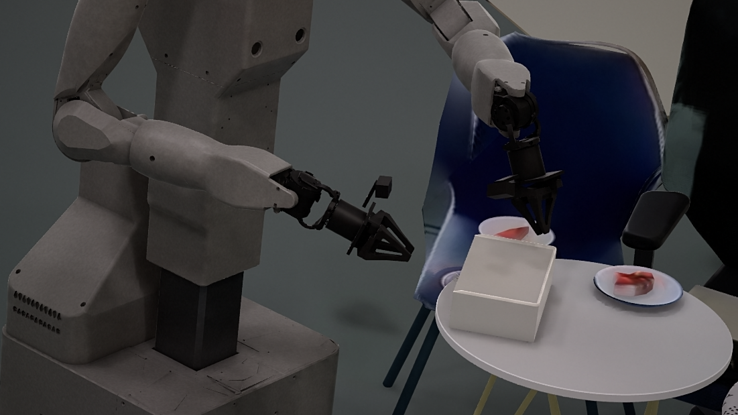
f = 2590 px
Less than 1000cm from the camera: is that where the red chunk located at (637,286) is? True or false? True.
Length of the straight line joining the spot at (145,357) and the box located at (484,302)? In cm, please. 92cm.
For this image, determine the depth of the spot at (182,182). In cm, please. 454cm.
What is the Euclidean distance between the spot at (182,182) and the red chunk located at (637,286)? In cm, please. 82cm.
What's the camera depth reading for the box located at (484,302)? In cm, please. 436cm.
Find the depth of the spot at (164,39). In cm, please. 478cm.
What's the camera depth reading for the spot at (155,192)? In cm, please. 490cm.
